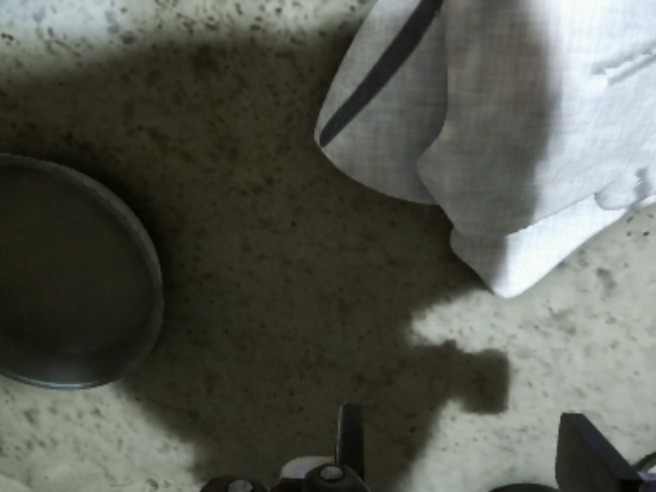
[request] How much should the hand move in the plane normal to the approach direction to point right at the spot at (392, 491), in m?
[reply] The gripper should go 0.008 metres left and 0.129 metres down.
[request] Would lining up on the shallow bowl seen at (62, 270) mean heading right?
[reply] no
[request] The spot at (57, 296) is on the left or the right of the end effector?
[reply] Left, I think.
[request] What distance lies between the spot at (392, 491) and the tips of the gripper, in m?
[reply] My estimate: 0.218 metres.
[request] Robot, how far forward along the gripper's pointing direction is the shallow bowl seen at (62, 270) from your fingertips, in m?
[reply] I'd say 0.134 metres.
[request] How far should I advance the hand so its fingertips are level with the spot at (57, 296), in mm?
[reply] Roughly 140 millimetres.
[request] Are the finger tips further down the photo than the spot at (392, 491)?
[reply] No.
